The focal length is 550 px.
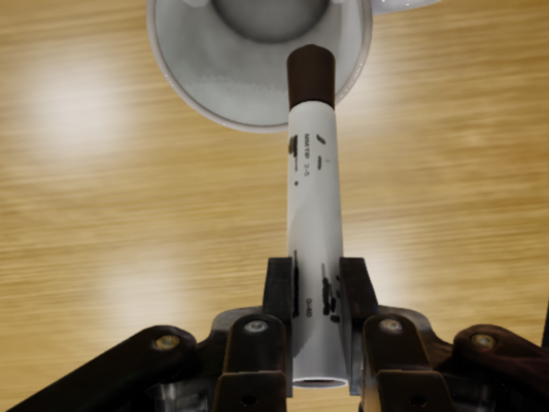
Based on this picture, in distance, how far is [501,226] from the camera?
412 millimetres

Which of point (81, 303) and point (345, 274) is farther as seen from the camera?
point (81, 303)

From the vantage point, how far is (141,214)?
415mm

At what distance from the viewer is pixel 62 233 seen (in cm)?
42.6

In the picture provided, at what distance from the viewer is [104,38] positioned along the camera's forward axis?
0.35 m

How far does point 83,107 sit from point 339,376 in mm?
290

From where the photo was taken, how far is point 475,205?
403 millimetres

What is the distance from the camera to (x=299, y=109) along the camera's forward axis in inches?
7.24

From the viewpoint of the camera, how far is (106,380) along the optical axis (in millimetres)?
100

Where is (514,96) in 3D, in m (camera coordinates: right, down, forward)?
(0.159, -0.073, 0.358)

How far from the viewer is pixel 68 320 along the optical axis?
47.4cm

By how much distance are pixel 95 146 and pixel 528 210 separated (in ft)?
1.05

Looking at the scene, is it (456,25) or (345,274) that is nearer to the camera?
(345,274)

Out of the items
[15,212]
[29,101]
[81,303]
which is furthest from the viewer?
[81,303]

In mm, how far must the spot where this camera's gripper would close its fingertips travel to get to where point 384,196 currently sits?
250

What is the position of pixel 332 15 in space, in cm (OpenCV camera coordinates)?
(3.2, -10.6, 30.4)

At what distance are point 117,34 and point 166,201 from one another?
0.12m

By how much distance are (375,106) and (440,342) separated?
26.5 cm

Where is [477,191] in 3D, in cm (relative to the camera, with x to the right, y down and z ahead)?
(14.9, -1.1, 39.7)

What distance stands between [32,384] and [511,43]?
0.49 metres

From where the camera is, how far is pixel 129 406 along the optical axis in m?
0.11

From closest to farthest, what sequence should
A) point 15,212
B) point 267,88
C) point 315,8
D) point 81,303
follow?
point 267,88
point 315,8
point 15,212
point 81,303

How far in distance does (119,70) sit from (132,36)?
0.02m

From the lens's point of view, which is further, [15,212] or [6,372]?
[6,372]

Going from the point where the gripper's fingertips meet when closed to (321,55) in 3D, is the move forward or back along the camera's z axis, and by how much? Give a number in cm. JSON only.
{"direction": "forward", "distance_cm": 2.9}

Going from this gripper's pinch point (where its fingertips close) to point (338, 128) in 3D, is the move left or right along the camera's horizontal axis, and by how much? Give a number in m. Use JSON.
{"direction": "right", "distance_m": 0.031}

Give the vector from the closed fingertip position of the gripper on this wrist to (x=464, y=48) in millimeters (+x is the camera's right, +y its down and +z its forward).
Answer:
(108, -124, 179)
